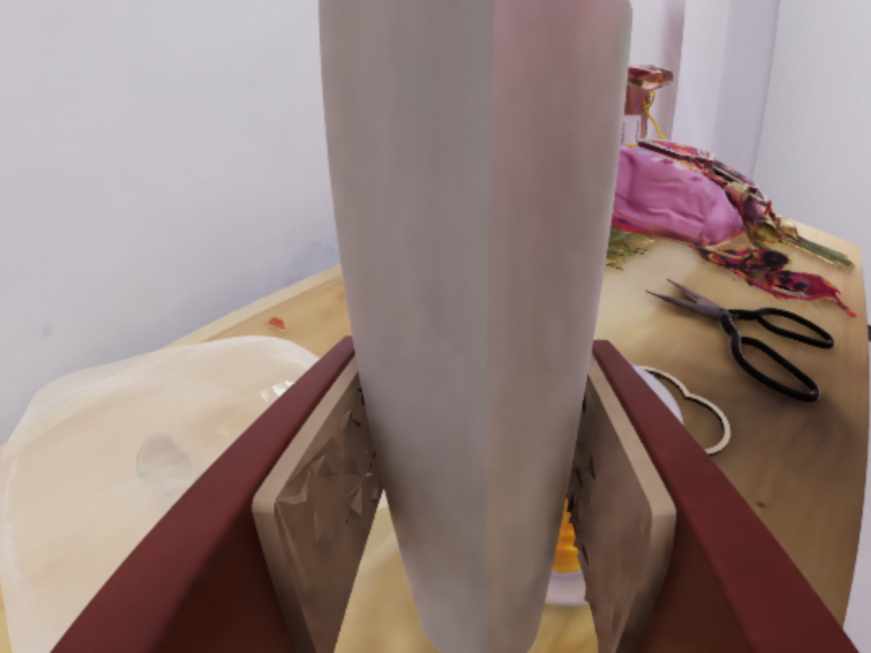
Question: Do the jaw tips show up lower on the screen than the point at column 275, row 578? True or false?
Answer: False.

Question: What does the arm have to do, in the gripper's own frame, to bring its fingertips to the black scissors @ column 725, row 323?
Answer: Right: 162 millimetres, down: 48 millimetres, forward: 227 millimetres.

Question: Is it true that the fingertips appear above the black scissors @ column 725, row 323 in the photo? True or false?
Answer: False.

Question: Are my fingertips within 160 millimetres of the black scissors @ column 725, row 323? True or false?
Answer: False.

